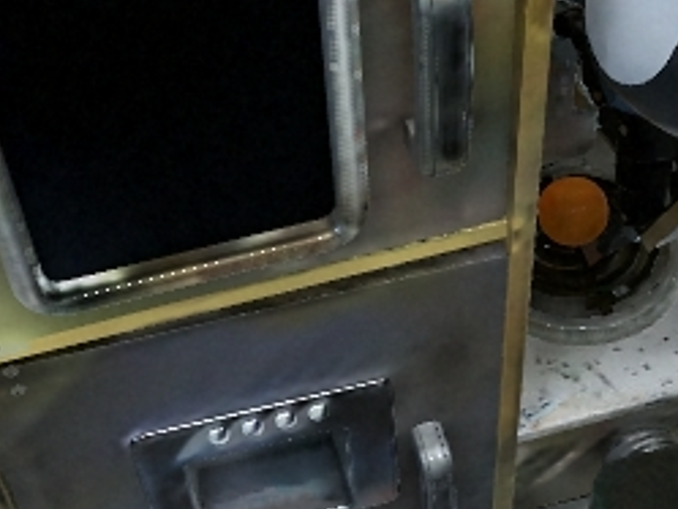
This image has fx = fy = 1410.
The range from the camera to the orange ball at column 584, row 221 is 83.2 centimetres.
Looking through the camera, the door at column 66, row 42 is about 50.3 centimetres away.
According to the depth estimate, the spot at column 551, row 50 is 58.3 centimetres from the camera.
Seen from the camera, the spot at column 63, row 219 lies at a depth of 57.1 centimetres.
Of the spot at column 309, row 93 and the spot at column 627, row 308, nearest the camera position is the spot at column 309, row 93.
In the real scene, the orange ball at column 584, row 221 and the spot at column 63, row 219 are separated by 36.6 centimetres, point to point.
